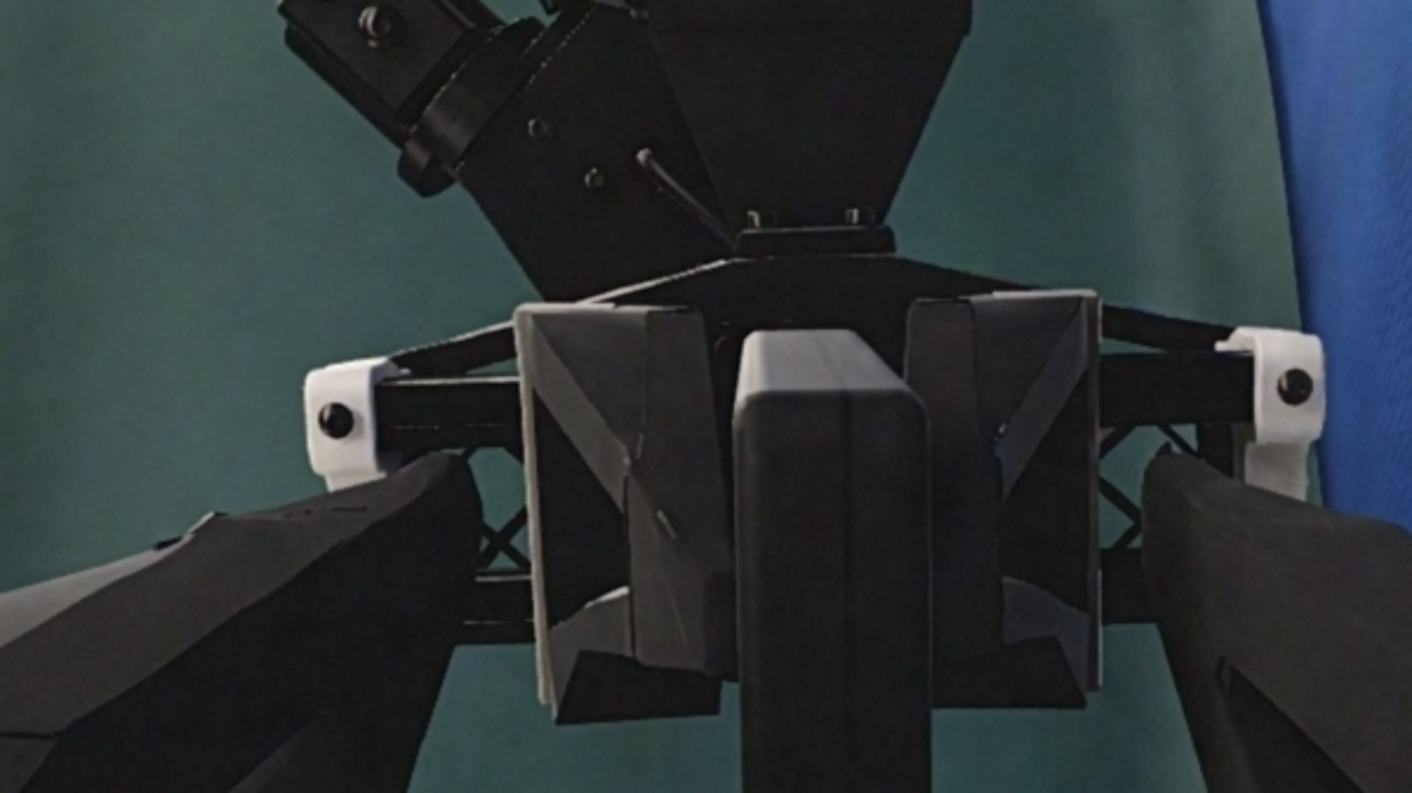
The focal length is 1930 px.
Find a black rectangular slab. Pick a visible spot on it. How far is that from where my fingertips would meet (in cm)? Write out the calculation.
Where the fingertips would meet: pixel (810, 499), depth: about 16.3 cm
Black rectangular slab: pixel (838, 620), depth: about 13.7 cm
Forward = object depth - fingertip depth = 13.7 - 16.3 = -2.6 cm
Right of the fingertips: about 0.2 cm
Down from the fingertips: about 1.0 cm
Total distance = sqrt(forward^2 + right^2 + down^2) = sqrt((-2.6)^2 + 0.2^2 + 1.0^2) = 2.8 cm
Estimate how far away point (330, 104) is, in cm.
70.5
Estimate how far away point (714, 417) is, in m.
0.24
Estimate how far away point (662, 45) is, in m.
0.33
